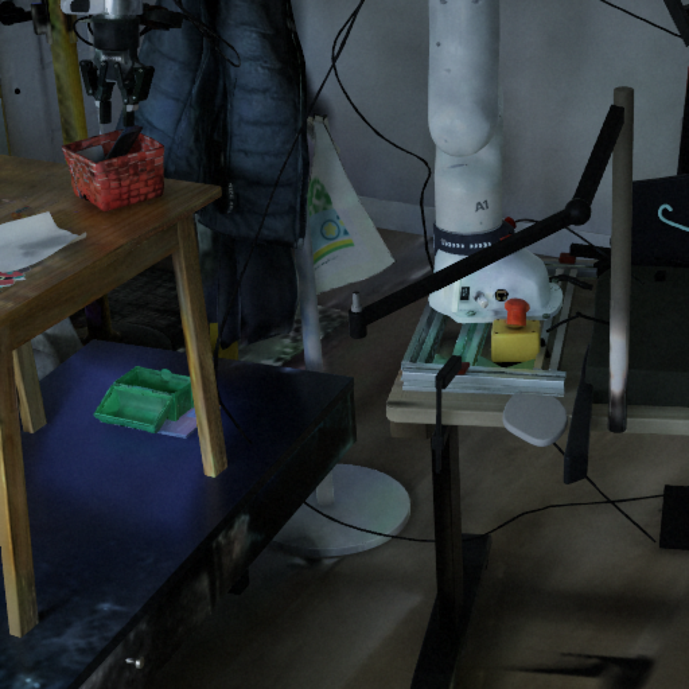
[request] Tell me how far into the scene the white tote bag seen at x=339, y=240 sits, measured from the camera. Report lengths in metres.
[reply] 3.31 metres.
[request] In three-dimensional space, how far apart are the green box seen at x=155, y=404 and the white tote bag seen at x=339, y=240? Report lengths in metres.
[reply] 0.52 metres.
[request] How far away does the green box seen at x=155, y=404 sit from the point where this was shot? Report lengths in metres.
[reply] 3.11 metres.
